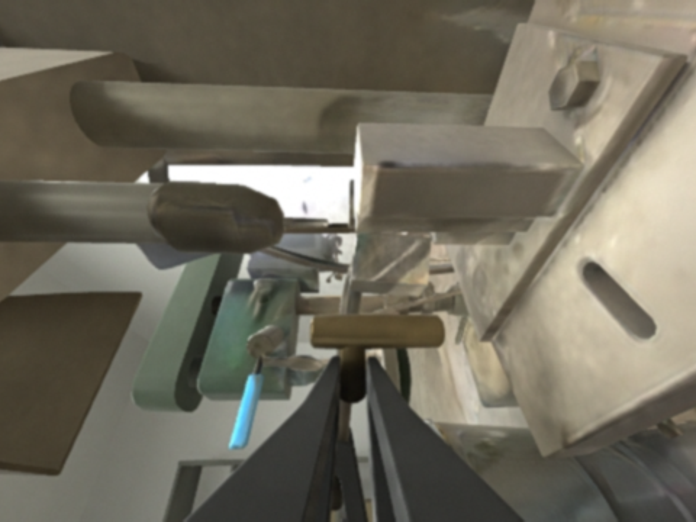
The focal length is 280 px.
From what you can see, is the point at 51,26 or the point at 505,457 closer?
the point at 51,26

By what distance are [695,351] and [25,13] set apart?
441 mm

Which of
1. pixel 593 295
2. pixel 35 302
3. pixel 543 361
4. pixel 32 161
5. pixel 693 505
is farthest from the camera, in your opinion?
pixel 693 505

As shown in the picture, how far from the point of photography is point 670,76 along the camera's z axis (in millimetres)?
78

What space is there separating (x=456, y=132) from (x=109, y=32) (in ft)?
0.991

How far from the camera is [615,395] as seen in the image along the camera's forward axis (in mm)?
98

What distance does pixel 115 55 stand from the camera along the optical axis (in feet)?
0.765

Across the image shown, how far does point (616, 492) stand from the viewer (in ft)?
1.370

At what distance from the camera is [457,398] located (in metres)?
1.308

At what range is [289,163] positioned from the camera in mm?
323

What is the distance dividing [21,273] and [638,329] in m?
0.296

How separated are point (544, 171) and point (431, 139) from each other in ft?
0.140

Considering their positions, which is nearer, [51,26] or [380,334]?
[380,334]

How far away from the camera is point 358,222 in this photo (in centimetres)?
12.5

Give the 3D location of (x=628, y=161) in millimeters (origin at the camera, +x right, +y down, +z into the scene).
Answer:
(97, -34, 95)

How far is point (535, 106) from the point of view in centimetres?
12.8

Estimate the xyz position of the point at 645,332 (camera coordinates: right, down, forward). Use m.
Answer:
(0.101, 0.024, 0.093)

